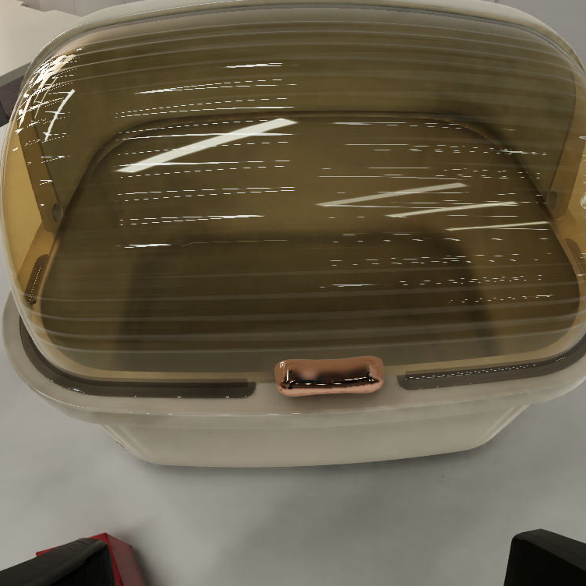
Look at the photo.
distance camera to the cream box seen at [298, 269] (millimetres): 158
pixel [48, 466] depth from viewpoint (millimetres): 297
pixel [372, 362] camera range (millimetres): 179
pixel [401, 428] depth estimate (millimetres): 243
pixel [116, 467] camera depth (millimetres): 300
pixel [358, 382]/pixel [418, 532] farther from lens: pixel [418, 532]
depth reading for pixel [289, 413] (millimetres): 184
